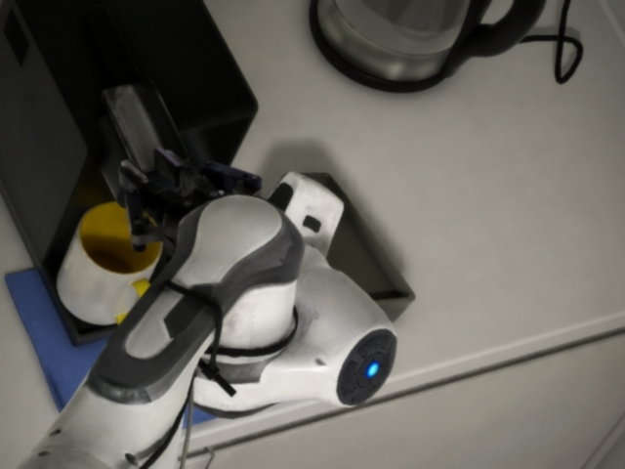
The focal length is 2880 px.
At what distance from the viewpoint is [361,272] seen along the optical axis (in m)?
2.85

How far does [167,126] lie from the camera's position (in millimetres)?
2615

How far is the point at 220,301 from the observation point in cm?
217.1

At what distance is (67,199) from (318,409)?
0.35 m

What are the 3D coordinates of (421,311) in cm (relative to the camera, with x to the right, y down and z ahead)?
(11.0, 7.7, 290.0)

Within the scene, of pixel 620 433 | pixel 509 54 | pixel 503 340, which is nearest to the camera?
pixel 503 340

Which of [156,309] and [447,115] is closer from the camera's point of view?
[156,309]

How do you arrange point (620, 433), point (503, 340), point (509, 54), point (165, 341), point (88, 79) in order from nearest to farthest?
1. point (165, 341)
2. point (88, 79)
3. point (503, 340)
4. point (509, 54)
5. point (620, 433)

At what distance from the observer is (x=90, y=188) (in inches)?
105.15

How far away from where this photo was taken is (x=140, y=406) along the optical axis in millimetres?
2098

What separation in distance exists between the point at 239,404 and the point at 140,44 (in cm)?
51.3

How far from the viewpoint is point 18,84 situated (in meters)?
2.71

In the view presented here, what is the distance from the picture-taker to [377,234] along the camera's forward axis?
2.94m

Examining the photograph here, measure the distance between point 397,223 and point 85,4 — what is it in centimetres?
44.8

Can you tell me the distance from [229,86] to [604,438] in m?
0.88

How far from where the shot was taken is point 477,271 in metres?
2.94

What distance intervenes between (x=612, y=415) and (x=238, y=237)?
44.39 inches

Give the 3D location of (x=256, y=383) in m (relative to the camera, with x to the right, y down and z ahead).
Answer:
(-0.044, 0.118, 2.275)

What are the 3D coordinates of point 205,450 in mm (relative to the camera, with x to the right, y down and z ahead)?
(-106, 214, 2845)

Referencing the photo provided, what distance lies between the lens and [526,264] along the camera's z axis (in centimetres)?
296.7

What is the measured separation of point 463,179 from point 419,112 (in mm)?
89

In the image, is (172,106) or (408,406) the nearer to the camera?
(172,106)
